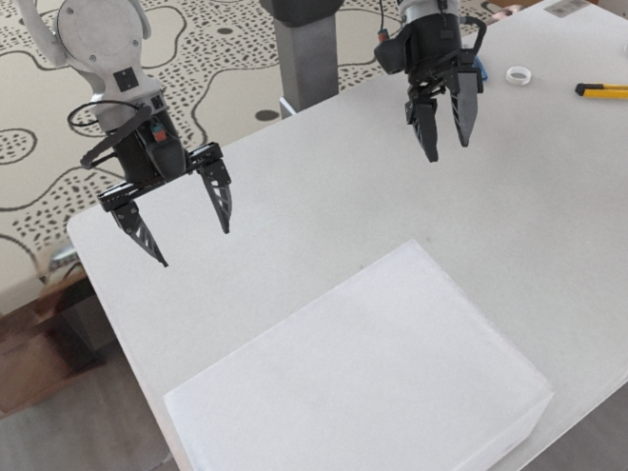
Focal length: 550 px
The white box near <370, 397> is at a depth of 0.55 m.
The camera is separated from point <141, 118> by 0.51 m.
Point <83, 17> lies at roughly 0.51 m from the camera.
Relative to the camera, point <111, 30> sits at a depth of 0.53 m.
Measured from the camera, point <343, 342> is 0.60 m away.
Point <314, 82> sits 1.15 m from the camera.
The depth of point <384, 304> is 0.62 m.
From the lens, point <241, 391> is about 0.57 m away.
